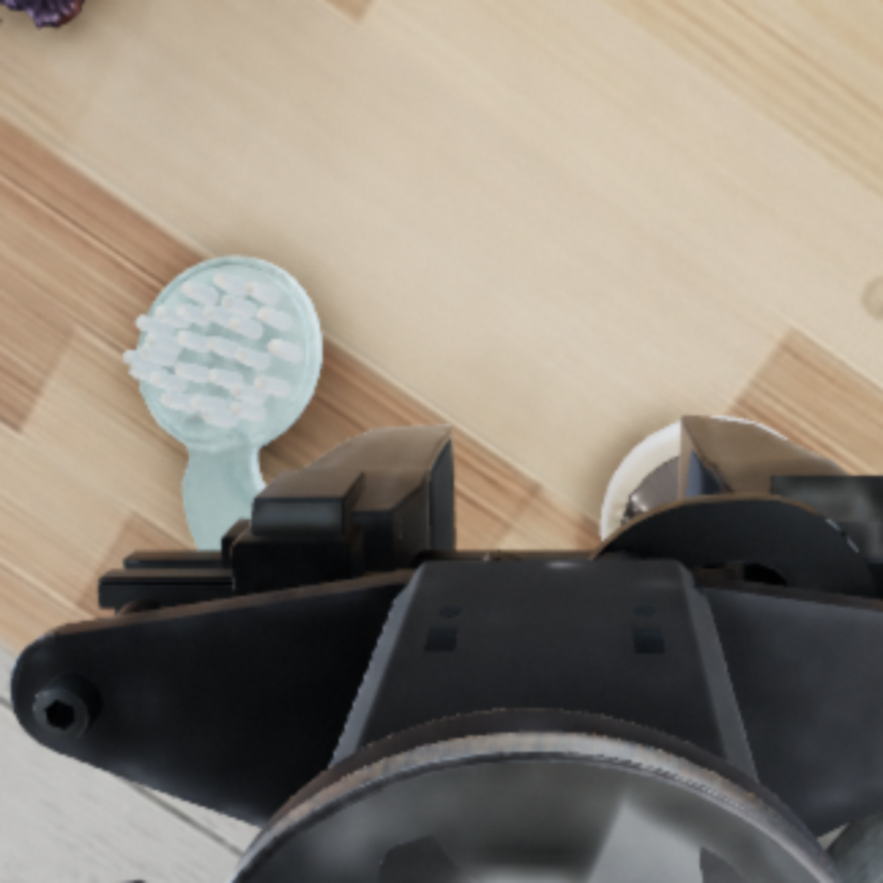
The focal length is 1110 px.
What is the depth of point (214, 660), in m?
0.10
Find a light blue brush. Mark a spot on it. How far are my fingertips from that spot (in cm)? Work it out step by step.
Where the fingertips would meet: pixel (563, 485), depth ≈ 16.7 cm
Light blue brush: pixel (250, 343), depth ≈ 23.2 cm
Ahead = object depth - fingertip depth = 23.2 - 16.7 = 6.5 cm
Right of the fingertips ≈ -6.7 cm
Down from the fingertips ≈ -2.6 cm
Distance = √(ahead² + right² + down²) = √(6.5² + (-6.7)² + (-2.6)²) = 9.7 cm
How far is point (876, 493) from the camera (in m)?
0.12
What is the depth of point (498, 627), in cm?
8.9
